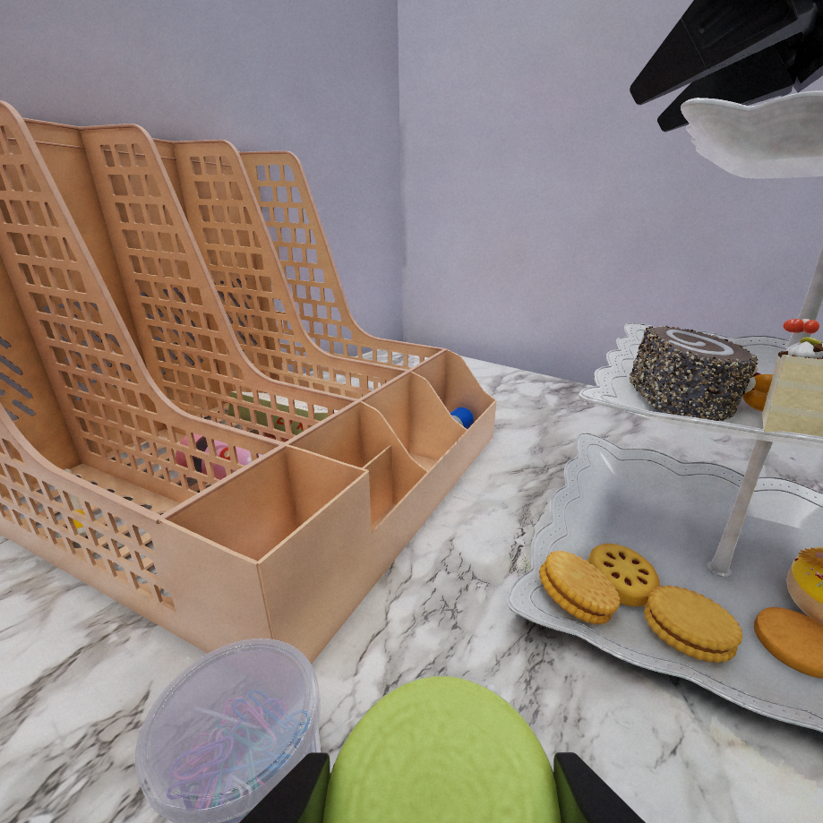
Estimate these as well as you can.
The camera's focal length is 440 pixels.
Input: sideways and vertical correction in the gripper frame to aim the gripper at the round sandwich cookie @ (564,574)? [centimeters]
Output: Right by 7.3 centimeters / down by 2.2 centimeters.
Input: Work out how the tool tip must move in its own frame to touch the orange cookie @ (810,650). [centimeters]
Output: Right by 20.7 centimeters / down by 6.0 centimeters / forward by 15.4 centimeters.
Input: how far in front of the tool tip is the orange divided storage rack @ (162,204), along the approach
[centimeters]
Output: Roughly 26.3 centimeters.
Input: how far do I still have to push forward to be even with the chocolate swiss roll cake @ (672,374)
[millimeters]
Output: Roughly 139 millimeters.
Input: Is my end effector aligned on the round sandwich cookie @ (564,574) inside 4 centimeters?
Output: No.
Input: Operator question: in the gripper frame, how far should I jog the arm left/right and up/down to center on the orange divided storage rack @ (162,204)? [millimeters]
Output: Left by 218 millimeters / up by 236 millimeters.
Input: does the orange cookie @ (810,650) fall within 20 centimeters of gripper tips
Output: No.
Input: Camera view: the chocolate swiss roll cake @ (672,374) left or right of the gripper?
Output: Right.
